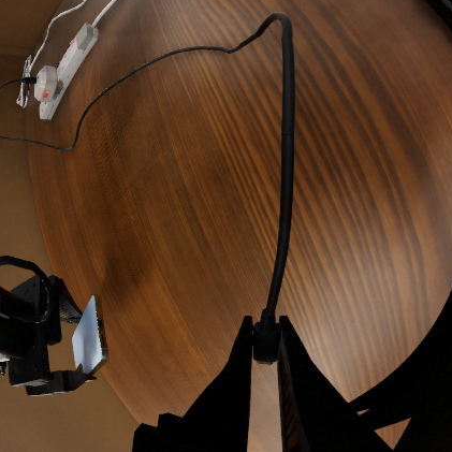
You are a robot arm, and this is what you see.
How far away does the phone sit from the point where this was shot?
19.2 cm
How far away does the black charger cable sit from the point where this was shot?
5.9 cm
Sideways move to line up with the black charger cable, please.
Right by 0.5 cm
Should the end effector go left or right so it's aligned with the phone?
Left
